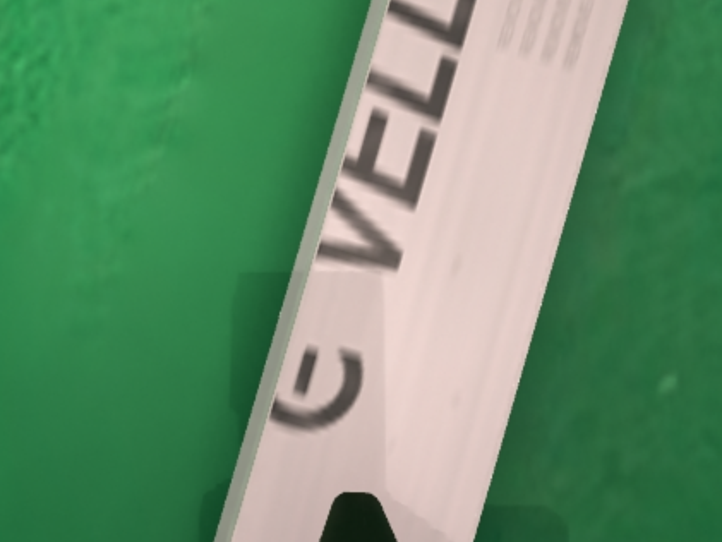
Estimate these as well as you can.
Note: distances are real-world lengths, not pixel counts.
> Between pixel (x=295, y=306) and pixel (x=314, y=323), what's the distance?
0.5 cm
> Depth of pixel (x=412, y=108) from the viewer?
13.1 cm
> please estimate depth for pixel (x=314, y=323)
12.9 cm
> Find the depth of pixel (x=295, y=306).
13.2 cm
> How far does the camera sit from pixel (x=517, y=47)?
13.2 cm
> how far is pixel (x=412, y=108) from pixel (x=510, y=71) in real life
1.7 cm
